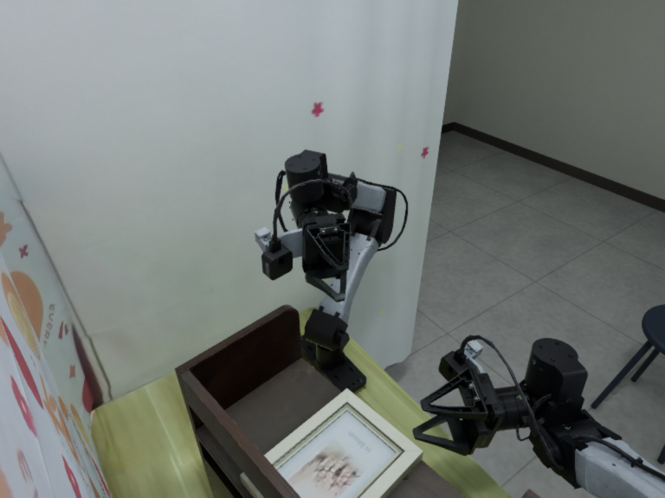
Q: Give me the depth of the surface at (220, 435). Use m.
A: About 0.556 m
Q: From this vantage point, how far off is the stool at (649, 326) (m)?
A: About 1.580 m
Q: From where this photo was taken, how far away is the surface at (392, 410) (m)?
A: About 0.985 m
